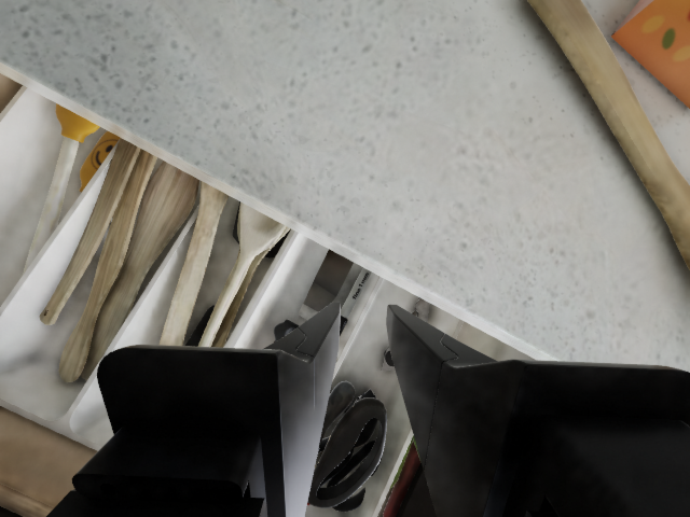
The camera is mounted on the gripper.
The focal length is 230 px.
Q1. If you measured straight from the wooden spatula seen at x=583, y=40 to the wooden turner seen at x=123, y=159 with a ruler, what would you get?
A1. Approximately 34.4 centimetres

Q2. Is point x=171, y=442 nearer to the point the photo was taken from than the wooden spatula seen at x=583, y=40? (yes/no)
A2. Yes

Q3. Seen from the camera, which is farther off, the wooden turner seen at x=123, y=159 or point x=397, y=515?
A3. Point x=397, y=515

